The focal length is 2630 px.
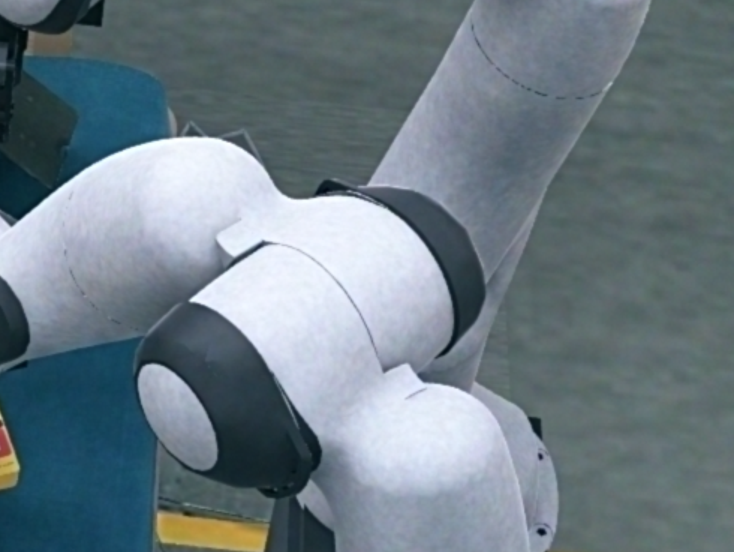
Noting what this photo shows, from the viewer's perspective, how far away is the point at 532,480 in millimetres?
2151

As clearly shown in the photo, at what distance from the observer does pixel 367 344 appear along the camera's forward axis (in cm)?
144.5

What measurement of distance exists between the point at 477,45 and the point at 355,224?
34.5 cm

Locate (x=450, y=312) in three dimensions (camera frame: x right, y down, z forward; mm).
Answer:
(47, 21, 1489)

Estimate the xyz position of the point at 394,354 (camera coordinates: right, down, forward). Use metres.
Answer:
(0.015, 0.044, 1.461)

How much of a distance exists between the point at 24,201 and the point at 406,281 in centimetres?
97.6

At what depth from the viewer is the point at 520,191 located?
72.97 inches

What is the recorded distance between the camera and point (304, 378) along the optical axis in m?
1.423

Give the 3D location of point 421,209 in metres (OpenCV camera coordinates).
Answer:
(0.031, -0.038, 1.494)

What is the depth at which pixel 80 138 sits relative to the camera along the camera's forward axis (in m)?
2.445

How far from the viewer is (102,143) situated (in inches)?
96.30

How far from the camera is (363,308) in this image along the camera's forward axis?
4.742ft

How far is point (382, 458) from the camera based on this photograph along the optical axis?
1.429m

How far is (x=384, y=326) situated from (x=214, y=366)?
104mm

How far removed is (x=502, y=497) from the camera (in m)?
1.450
